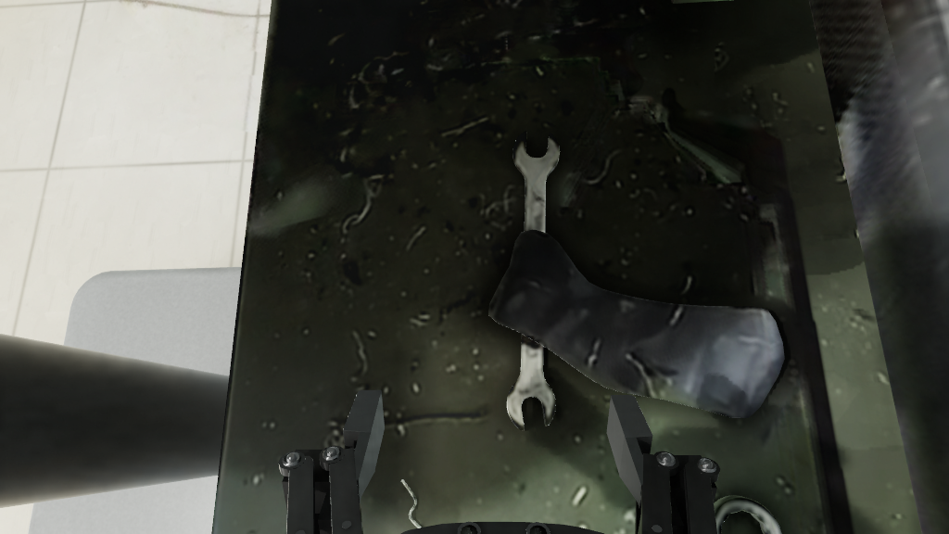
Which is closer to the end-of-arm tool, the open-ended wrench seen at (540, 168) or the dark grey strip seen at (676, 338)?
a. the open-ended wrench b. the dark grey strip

b.

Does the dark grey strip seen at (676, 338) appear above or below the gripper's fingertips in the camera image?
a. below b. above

b.

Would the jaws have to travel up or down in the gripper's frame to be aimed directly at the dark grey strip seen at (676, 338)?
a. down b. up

a.

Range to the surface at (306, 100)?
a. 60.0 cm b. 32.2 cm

b.

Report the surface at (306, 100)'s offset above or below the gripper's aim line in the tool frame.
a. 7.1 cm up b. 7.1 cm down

a.

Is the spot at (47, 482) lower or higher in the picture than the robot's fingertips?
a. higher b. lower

b.

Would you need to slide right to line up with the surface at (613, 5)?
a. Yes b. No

a.

